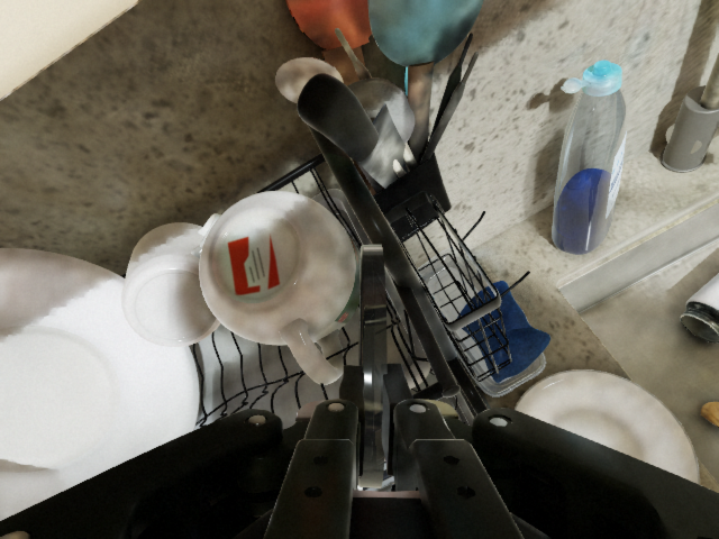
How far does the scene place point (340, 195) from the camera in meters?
0.428

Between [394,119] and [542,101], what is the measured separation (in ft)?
0.816

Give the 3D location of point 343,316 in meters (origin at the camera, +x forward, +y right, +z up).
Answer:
(0.321, -0.013, -0.036)

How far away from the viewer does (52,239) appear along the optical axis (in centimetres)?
38.4

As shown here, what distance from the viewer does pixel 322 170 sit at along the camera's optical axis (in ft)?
1.432

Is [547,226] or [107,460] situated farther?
[547,226]

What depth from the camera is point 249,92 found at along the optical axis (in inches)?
13.66

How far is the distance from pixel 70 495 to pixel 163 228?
0.334 m

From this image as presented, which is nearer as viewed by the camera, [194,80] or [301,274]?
[301,274]

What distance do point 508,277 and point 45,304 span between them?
561 mm

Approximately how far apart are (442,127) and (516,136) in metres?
0.221

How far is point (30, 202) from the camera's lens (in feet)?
1.151

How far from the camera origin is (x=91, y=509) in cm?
6.8

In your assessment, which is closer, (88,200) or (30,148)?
(30,148)

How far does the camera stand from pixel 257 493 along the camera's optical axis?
0.100 meters

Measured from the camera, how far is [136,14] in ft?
0.916

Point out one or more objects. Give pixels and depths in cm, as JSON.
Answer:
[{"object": "bottle", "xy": [584, 170], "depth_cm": 44.7}, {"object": "black dish rack", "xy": [392, 203], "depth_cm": 40.2}, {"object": "white mug", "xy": [287, 245], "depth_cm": 27.7}, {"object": "black utensil", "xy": [352, 122], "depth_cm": 22.2}]

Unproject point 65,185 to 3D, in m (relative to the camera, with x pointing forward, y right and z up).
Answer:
(0.351, -0.249, 0.071)
